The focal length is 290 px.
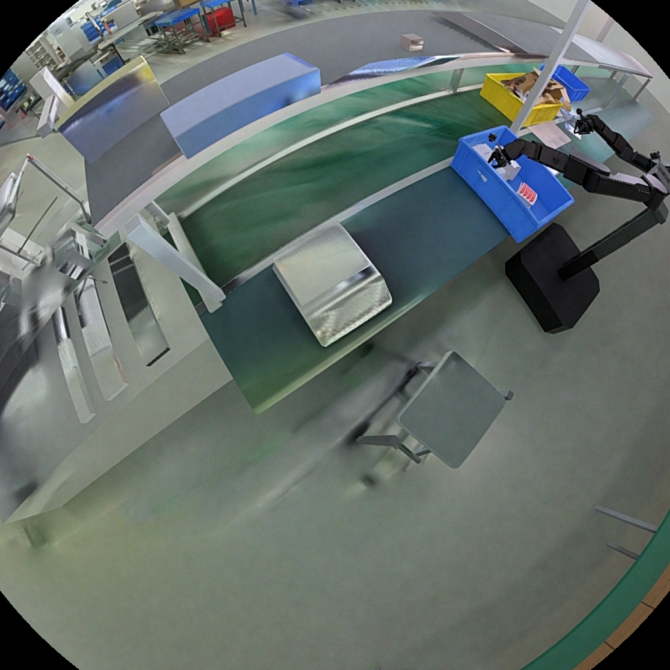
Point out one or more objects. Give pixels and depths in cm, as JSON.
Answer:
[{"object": "pale pinkish sheet", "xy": [542, 129], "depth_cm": 113.4}]

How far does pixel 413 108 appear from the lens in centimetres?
114.2

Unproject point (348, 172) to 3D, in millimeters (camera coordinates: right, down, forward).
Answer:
(55, -663, 1058)

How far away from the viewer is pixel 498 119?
114.2cm

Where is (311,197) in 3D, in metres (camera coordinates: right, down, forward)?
(-0.092, -0.530, 1.036)

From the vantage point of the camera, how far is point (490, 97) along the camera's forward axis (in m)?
1.146

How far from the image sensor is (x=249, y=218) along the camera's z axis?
102.6 cm

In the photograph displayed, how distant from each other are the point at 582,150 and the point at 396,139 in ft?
4.511

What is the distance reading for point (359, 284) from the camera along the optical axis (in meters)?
0.873

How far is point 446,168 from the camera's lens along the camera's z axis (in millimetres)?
1056

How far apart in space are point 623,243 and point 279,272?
65.81 inches

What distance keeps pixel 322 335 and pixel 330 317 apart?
59mm

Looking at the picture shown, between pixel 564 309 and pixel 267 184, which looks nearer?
pixel 267 184

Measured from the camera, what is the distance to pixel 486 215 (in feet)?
3.313

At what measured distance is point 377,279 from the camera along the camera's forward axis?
87.5cm

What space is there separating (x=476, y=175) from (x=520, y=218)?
0.260 meters

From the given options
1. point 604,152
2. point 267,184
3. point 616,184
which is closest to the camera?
point 616,184

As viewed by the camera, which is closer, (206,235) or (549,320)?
(206,235)
